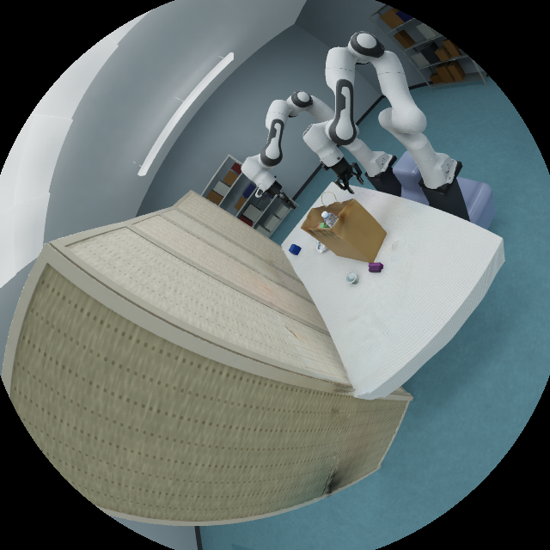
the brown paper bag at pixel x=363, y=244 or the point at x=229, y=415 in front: point at x=229, y=415
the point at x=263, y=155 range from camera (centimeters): 77
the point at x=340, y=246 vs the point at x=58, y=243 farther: point at x=340, y=246
